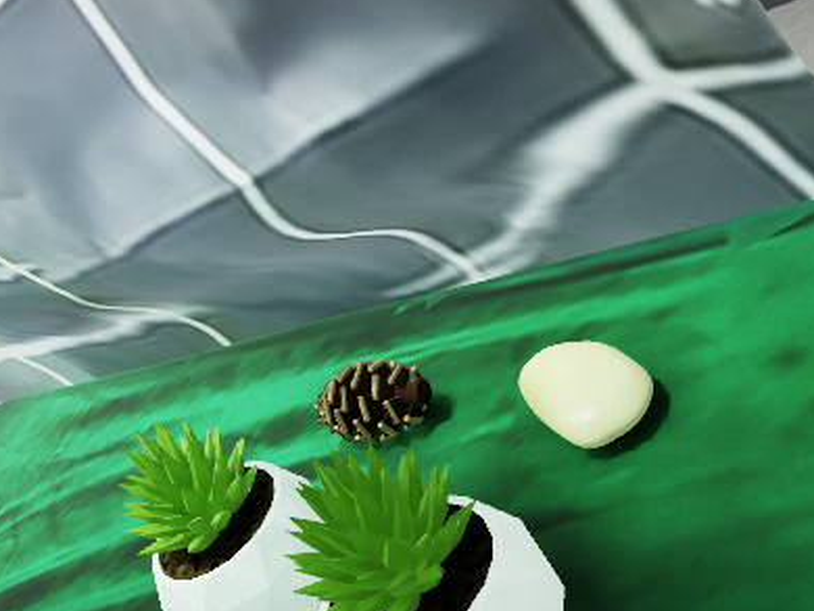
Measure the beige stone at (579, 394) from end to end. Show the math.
Real size ≈ 3.3 cm
Edge pixels: (549, 426), (622, 352)
Size in pixels = √((622 - 549)² + (426 - 352)²) = 104 px
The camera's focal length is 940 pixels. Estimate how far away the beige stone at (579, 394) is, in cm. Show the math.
Distance = focal length × real size / size in pixels = 940 × 3.3 / 104 = 29.8 cm
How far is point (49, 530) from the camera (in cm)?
49.0
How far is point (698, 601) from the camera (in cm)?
23.5
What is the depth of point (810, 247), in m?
0.30
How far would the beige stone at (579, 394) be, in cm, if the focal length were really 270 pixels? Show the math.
Distance = focal length × real size / size in pixels = 270 × 3.3 / 104 = 8.6 cm
